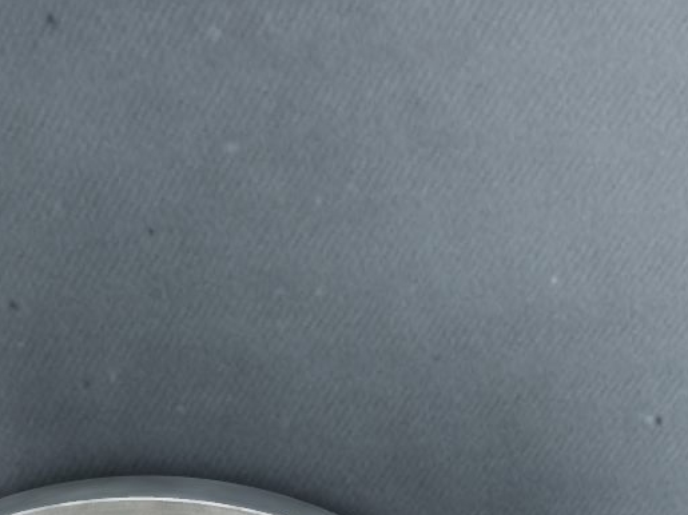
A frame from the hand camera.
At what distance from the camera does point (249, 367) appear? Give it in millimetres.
223
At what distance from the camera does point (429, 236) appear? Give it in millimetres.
216
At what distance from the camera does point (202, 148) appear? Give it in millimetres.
212
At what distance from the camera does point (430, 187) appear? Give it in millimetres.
213
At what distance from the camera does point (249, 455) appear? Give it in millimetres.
228
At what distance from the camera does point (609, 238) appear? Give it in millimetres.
216
